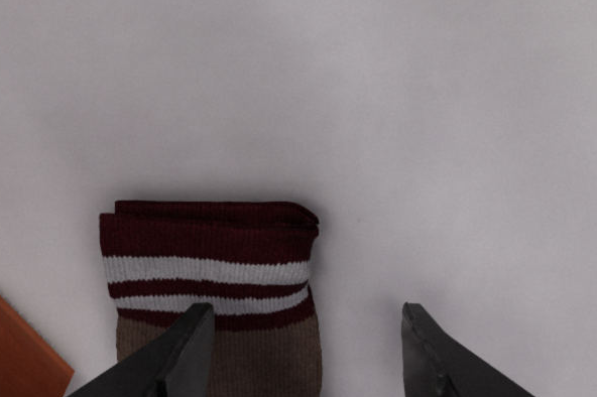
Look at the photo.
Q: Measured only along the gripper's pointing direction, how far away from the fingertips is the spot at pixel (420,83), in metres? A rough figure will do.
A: 0.01 m forward.
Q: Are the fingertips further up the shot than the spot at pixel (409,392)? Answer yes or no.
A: Yes.
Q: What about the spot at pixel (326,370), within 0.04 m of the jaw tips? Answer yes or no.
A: no
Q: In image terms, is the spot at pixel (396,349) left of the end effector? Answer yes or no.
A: no
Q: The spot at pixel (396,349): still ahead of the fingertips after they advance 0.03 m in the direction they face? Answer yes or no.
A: yes
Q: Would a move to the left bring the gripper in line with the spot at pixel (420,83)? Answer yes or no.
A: no
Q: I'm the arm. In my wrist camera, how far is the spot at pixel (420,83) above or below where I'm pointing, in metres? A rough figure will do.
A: Should be 0.09 m up.
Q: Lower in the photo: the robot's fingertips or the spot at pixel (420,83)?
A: The robot's fingertips are lower in the photo.
